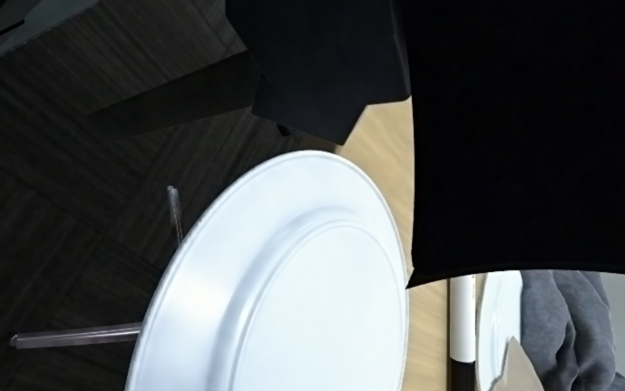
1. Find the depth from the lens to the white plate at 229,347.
It's 11.8 cm away.
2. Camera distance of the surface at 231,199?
13.1 cm, roughly.
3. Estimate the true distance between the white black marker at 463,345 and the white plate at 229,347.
About 25.0 cm, straight-line.
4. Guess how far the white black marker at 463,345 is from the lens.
Its depth is about 31.0 cm.
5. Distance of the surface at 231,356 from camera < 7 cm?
Nope
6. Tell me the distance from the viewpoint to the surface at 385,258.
I'd say 20.1 cm.
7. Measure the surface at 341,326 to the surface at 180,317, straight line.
Approximately 8.0 cm.
